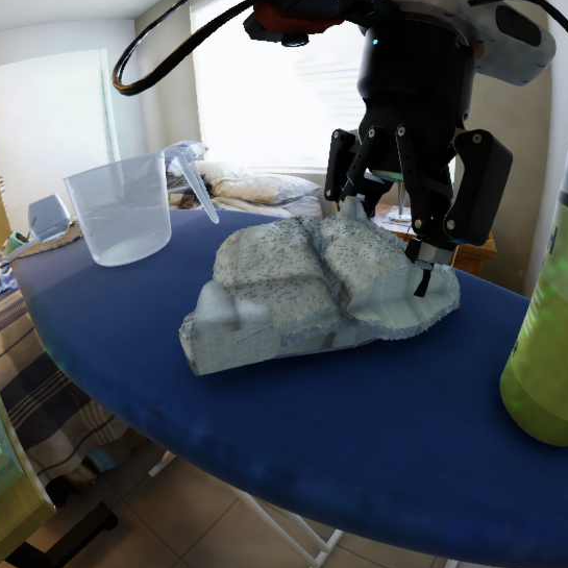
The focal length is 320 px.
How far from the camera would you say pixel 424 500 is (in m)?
0.092

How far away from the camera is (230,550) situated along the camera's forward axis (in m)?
0.694

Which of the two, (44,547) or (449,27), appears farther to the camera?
(44,547)

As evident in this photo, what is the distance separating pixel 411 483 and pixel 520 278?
66.67 inches

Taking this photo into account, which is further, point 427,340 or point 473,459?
point 427,340

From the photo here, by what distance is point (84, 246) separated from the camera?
0.464 m

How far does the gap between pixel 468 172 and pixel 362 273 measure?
2.95 inches

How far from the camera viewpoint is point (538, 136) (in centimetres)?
99.9

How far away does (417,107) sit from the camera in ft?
0.509

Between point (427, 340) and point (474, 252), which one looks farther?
point (474, 252)

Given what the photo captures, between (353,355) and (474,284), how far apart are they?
0.486ft

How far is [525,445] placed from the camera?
10.2cm

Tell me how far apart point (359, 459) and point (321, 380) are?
5.0 cm

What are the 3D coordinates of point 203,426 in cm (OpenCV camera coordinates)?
(-3.9, 6.7, 13.5)

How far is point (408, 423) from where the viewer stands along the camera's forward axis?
0.416ft

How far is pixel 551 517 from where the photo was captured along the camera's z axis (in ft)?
0.222

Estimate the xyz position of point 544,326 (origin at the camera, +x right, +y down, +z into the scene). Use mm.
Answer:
(106, 14, 96)
